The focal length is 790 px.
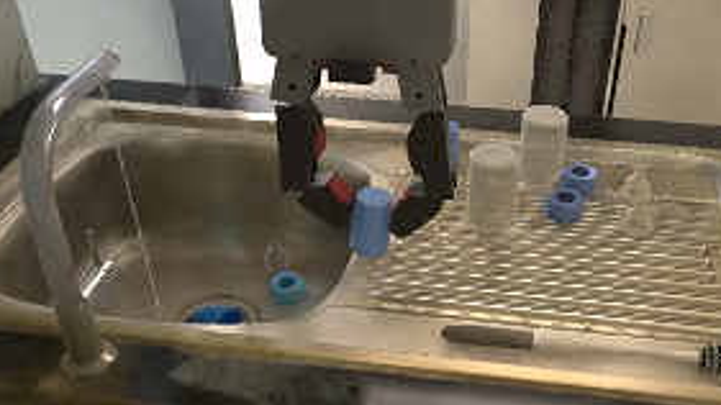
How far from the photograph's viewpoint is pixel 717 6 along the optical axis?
2.27 meters

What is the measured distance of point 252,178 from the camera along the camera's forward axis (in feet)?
3.71

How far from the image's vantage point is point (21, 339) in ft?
2.51

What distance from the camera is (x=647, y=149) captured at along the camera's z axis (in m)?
1.01

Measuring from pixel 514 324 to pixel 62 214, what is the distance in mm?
613

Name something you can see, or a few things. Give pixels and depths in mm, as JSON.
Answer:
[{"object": "bottle brush", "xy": [717, 365], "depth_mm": 695}, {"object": "metallic tap", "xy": [37, 170], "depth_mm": 628}, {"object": "translucent container", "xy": [496, 188], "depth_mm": 837}]

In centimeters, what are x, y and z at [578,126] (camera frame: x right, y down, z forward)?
(30.2, -10.5, 107.3)

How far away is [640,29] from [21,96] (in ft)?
5.88

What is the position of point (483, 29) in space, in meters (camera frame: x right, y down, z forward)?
(0.389, -0.543, 2.470)

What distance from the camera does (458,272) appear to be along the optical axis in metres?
0.85

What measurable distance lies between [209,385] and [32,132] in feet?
0.84

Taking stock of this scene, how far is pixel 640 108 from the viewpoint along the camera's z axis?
2.50 meters

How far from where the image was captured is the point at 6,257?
945 millimetres

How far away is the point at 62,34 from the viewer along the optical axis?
2371 mm

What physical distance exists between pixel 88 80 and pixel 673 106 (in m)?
2.17
